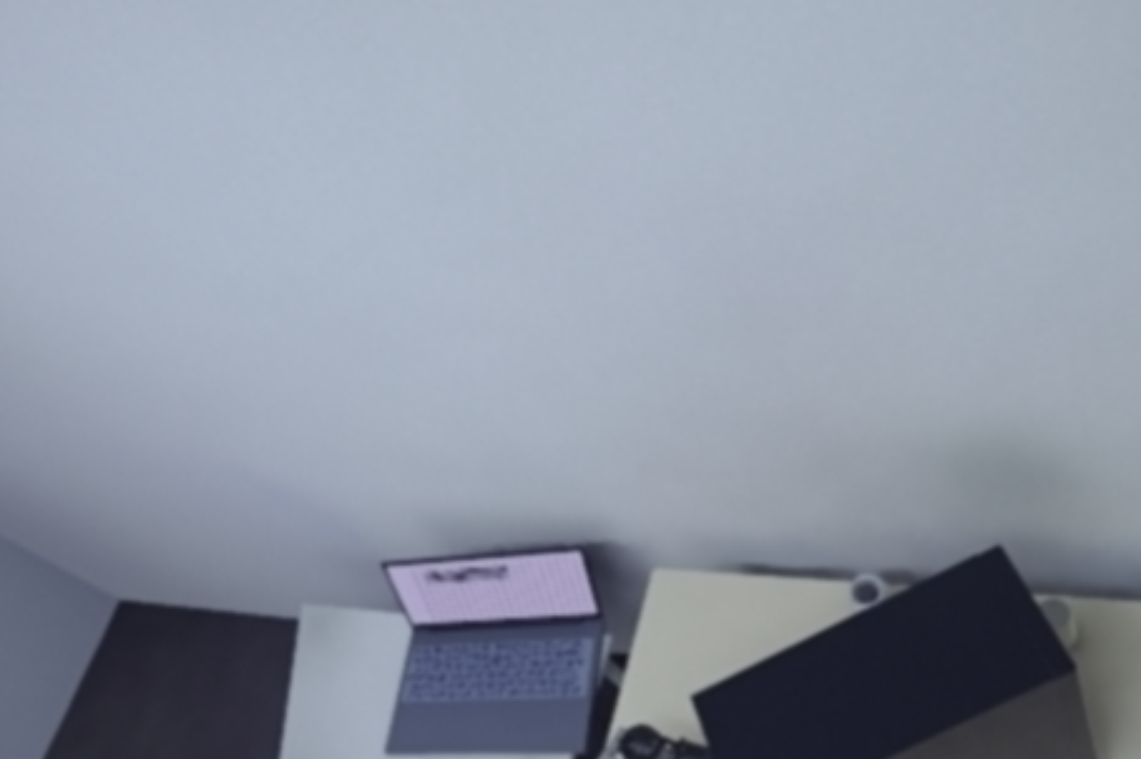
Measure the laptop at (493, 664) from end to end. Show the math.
Actual size ≈ 39.3 cm
Opposite edges: (491, 553), (496, 753)
Size in pixels = √((496 - 491)² + (753 - 553)²) = 200 px
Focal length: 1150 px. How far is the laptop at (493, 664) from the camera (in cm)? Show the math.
Distance from the camera = focal length · actual size / size in pixels = 1150 · 39.3 / 200 = 226.0 cm
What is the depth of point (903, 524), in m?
1.924
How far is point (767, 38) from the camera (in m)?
1.087
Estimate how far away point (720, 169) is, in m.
1.263
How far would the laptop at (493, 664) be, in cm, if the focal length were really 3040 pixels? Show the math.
Distance from the camera = focal length · actual size / size in pixels = 3040 · 39.3 / 200 = 597.4 cm
